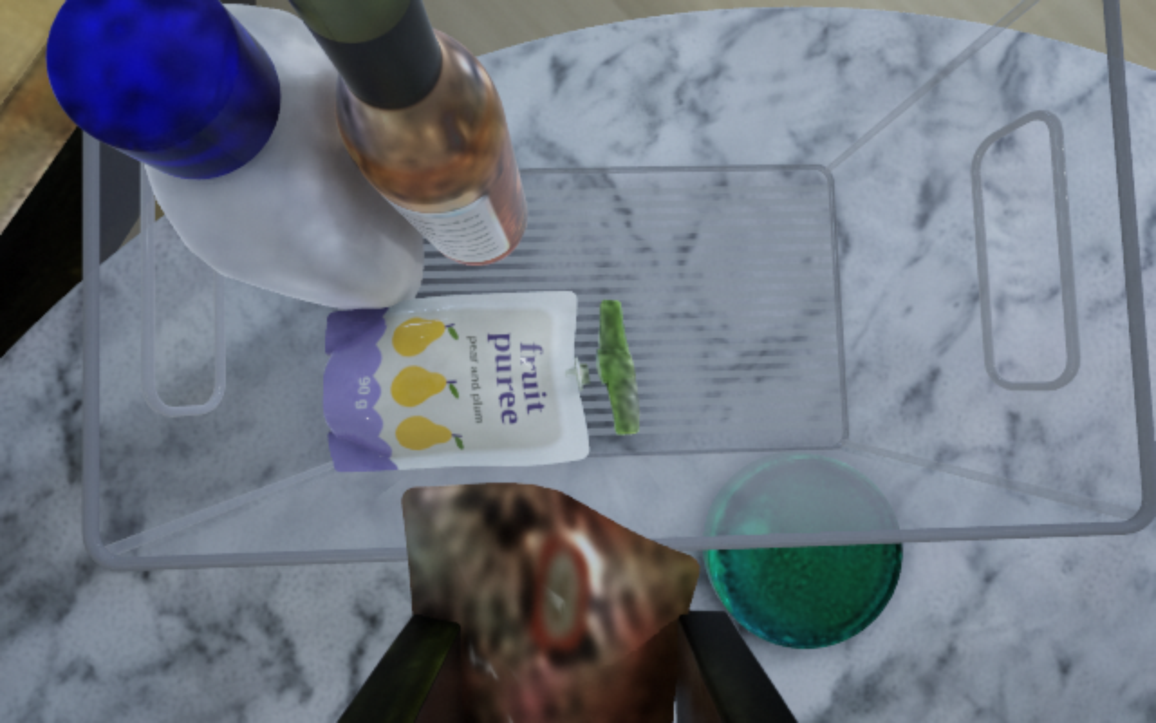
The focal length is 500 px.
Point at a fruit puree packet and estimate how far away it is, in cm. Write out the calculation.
Pixel: (414, 362)
Endpoints: (323, 386), (588, 376)
Size in the image = √((588 − 323)² + (386 − 376)²) = 265 px
Actual size ≈ 10.9 cm
Distance from the camera = focal length × actual size ÷ size in the image = 500 × 10.9 ÷ 265 = 20.6 cm
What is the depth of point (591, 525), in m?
0.064
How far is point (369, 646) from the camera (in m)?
0.237
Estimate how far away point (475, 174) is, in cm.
14.6
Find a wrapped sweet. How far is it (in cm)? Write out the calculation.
Pixel: (580, 581)
Endpoints: (411, 602), (691, 602)
Size in the image = 691 − 411 = 280 px
Actual size ≈ 3.6 cm
Distance from the camera = focal length × actual size ÷ size in the image = 500 × 3.6 ÷ 280 = 6.4 cm
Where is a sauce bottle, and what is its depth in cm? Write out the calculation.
Pixel: (456, 123)
Endpoints: (345, 149), (498, 91)
Size in the image = √((498 − 345)² + (149 − 91)²) = 164 px
Actual size ≈ 4.6 cm
Distance from the camera = focal length × actual size ÷ size in the image = 500 × 4.6 ÷ 164 = 14.0 cm
